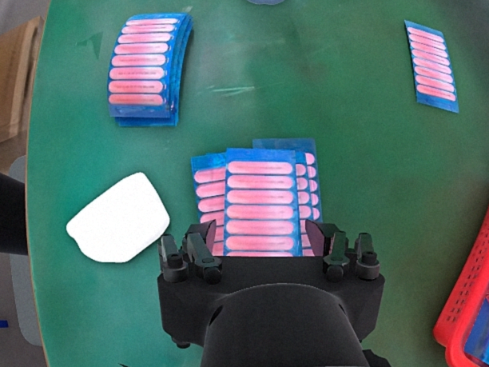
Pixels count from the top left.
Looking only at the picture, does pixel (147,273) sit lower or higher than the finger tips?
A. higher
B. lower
B.
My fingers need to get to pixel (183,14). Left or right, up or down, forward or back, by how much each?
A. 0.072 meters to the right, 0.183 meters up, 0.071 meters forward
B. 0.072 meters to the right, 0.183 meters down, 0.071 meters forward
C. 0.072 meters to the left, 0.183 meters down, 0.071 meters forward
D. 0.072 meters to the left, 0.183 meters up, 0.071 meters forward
D.
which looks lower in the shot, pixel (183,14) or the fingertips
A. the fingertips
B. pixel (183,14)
A.
